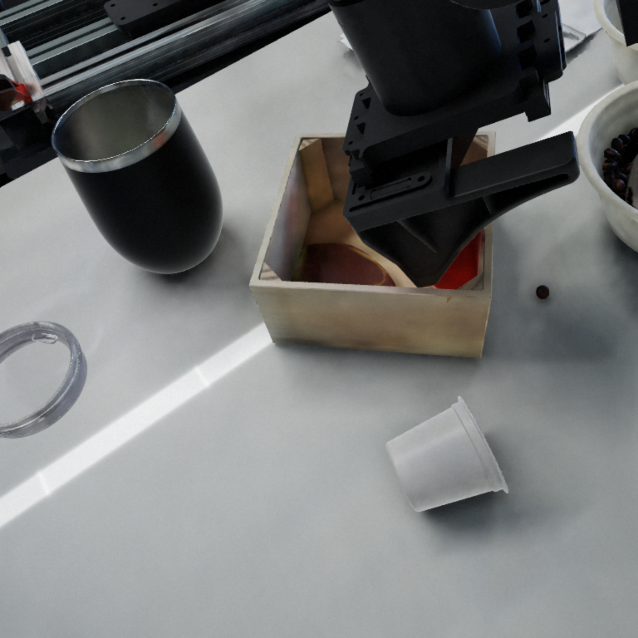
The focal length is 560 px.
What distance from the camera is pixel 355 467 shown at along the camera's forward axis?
309 mm

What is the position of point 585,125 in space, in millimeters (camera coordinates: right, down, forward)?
(169, -123, 352)

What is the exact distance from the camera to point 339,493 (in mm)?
302

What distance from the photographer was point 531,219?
0.388m

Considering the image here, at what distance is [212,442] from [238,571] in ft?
0.246

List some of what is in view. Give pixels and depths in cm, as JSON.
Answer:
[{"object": "black tumbler", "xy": [141, 140], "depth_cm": 39.3}]

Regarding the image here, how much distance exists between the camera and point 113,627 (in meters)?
0.281

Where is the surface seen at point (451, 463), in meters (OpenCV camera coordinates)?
(0.062, 0.068, 0.261)

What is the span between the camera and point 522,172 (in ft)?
0.734

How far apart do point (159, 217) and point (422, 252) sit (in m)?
0.166

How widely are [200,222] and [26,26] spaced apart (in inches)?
21.52

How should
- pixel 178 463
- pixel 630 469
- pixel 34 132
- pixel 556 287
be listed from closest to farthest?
1. pixel 630 469
2. pixel 178 463
3. pixel 556 287
4. pixel 34 132

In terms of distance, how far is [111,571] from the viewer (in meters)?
0.297

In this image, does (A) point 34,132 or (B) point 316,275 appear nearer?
(B) point 316,275

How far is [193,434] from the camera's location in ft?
1.100

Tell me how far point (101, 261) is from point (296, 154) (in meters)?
0.177

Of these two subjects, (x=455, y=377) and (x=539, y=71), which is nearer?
(x=539, y=71)

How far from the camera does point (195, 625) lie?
27.6cm
